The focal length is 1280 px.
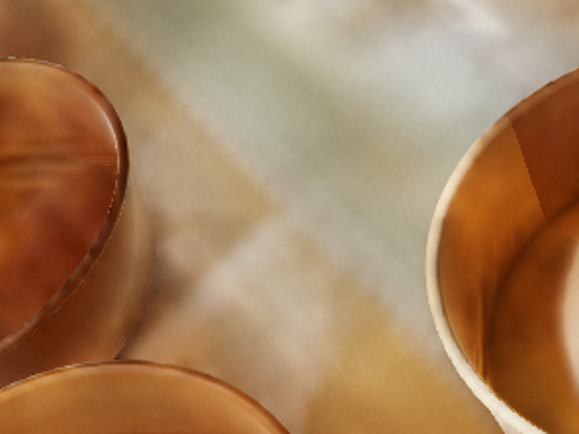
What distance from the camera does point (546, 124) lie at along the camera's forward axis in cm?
40.0

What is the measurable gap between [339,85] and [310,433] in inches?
6.08

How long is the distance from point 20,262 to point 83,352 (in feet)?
0.230

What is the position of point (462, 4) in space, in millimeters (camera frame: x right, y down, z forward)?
(68, -83, 504)

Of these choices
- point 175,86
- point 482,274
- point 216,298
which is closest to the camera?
point 482,274

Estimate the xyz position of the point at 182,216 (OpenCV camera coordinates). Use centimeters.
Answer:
(-3.9, 0.0, 47.4)

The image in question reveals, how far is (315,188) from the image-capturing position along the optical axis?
1.520ft

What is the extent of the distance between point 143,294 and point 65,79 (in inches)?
3.38

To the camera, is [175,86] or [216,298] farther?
[175,86]

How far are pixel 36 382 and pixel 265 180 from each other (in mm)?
131

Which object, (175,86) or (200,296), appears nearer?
(200,296)

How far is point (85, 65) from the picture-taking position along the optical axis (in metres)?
0.549

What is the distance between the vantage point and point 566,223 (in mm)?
416

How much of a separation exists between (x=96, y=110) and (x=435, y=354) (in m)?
0.153

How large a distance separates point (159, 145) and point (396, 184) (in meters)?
0.103

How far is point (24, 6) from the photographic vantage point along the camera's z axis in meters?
0.591

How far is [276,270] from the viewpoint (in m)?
0.444

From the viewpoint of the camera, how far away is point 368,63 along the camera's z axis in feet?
1.635

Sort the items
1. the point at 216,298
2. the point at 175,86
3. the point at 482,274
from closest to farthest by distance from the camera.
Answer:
the point at 482,274
the point at 216,298
the point at 175,86

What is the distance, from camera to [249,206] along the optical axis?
18.40 inches

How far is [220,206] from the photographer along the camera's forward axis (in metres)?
0.472

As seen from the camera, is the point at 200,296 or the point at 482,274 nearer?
the point at 482,274

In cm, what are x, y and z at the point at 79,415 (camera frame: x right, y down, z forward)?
(-6.4, 6.0, 38.7)
